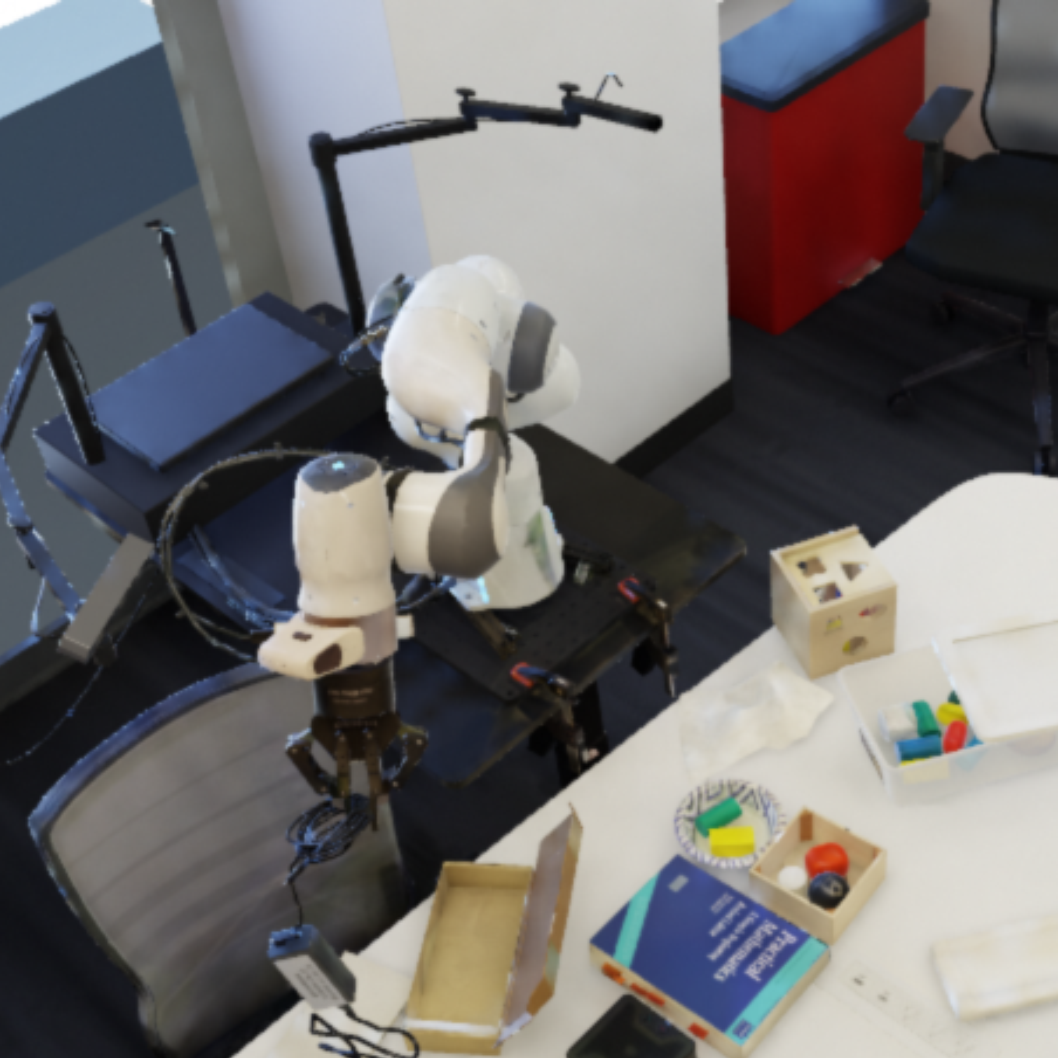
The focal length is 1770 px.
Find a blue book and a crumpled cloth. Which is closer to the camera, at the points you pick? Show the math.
Blue book: pixel (752, 956), depth ≈ 223.0 cm
Crumpled cloth: pixel (715, 731), depth ≈ 255.1 cm
Depths: 223.0 < 255.1
Closer: blue book
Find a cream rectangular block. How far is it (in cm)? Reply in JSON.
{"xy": [1010, 963], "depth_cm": 222.3}
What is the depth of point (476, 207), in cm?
333.7
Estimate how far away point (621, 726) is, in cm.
358.2
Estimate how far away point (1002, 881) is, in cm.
233.6
